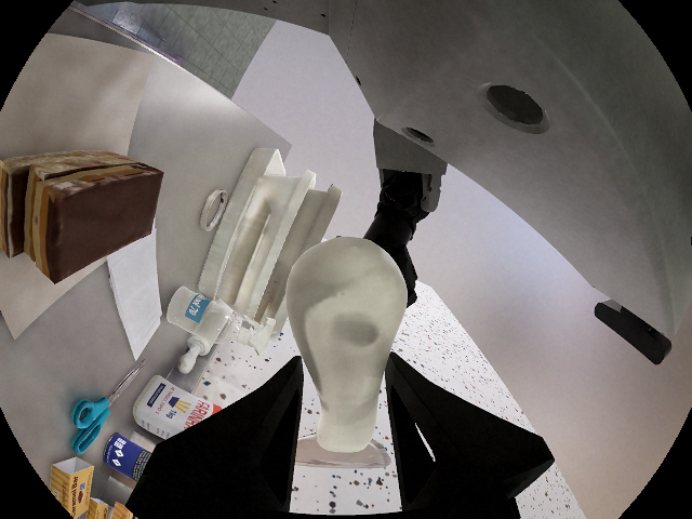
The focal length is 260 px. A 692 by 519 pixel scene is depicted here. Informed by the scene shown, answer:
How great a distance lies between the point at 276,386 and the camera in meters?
0.072

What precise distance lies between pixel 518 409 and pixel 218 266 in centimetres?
171.6

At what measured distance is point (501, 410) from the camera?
1079 millimetres

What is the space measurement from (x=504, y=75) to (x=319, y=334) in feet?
0.337

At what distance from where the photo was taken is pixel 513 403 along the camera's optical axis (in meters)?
1.182

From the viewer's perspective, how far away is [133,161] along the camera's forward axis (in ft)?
0.454

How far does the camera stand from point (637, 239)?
76 millimetres

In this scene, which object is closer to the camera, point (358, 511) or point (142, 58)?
point (142, 58)

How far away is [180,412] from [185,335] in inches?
10.19

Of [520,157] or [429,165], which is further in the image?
[429,165]

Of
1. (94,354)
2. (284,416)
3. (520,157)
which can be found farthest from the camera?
(94,354)

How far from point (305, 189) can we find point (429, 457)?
0.500m

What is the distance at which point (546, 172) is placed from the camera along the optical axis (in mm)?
104

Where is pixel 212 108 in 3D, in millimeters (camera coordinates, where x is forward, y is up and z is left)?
(279, 206, 182)

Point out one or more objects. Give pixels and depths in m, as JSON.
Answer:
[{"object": "teal handled scissors", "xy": [98, 408], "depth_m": 0.189}, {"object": "clear spray bottle", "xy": [183, 313], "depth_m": 0.408}]

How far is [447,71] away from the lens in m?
0.077

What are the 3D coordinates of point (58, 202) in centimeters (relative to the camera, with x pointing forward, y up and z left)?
(6.4, 2.6, 13.2)

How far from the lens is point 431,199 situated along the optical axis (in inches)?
13.74
